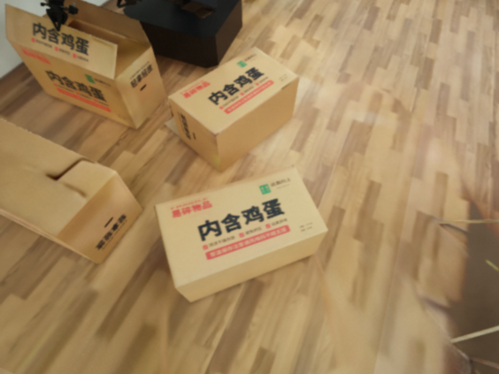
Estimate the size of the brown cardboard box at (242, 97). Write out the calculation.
Physical span ≈ 68.2 cm
Endpoints: (185, 142), (283, 65)
Span in the image = √((283 − 185)² + (142 − 65)²) = 125 px
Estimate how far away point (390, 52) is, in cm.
228.6
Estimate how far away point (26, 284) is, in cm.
123.6
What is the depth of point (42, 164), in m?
1.115
